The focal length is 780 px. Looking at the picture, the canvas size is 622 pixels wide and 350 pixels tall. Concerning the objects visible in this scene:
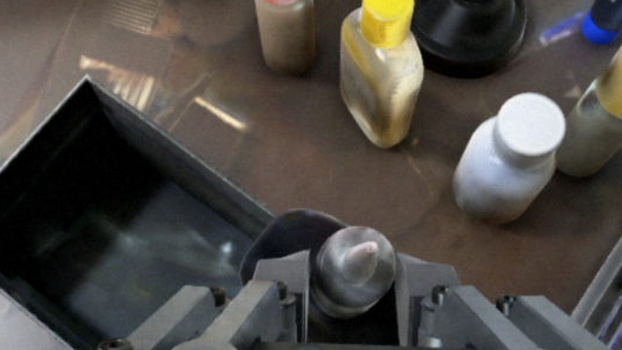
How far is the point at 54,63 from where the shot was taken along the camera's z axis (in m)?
0.483

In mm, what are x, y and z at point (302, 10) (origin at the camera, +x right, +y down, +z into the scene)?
(-5, -87, 410)

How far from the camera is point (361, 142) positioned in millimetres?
463

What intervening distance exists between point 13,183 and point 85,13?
16.0 cm

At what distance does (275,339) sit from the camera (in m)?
0.157

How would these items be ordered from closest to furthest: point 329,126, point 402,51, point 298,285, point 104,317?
1. point 298,285
2. point 402,51
3. point 104,317
4. point 329,126

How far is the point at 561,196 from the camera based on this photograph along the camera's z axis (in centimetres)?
45.0

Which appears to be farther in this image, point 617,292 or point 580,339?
point 617,292

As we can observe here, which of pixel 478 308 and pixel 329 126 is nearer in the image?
pixel 478 308

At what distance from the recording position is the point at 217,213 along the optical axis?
0.443 meters

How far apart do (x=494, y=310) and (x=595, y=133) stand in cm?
28.2

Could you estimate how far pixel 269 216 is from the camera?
1.180 feet

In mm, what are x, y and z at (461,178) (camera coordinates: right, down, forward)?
(81, 2, 425)

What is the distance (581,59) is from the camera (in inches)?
18.85

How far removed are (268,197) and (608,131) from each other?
0.612 feet

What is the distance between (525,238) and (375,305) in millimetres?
230

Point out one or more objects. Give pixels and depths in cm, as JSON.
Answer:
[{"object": "yellow capped bottle", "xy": [371, 72], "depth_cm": 38.3}, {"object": "red capped bottle", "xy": [291, 28], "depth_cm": 42.2}]

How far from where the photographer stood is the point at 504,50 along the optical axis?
46.2 centimetres
